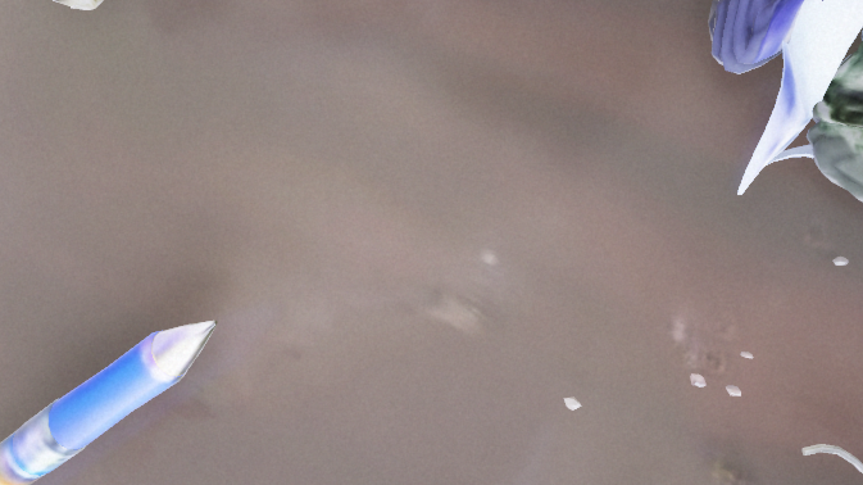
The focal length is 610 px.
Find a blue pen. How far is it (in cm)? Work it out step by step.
Pixel: (14, 459)
Opposite edges: (71, 391), (102, 433)
Size in pixels = √((102 − 71)² + (433 − 391)²) = 52 px
Actual size ≈ 1.3 cm
Depth = focal length × actual size / size in pixels = 610 × 1.3 / 52 = 15.2 cm
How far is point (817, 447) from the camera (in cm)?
10.2
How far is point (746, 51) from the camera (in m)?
0.095
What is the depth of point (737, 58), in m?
0.097
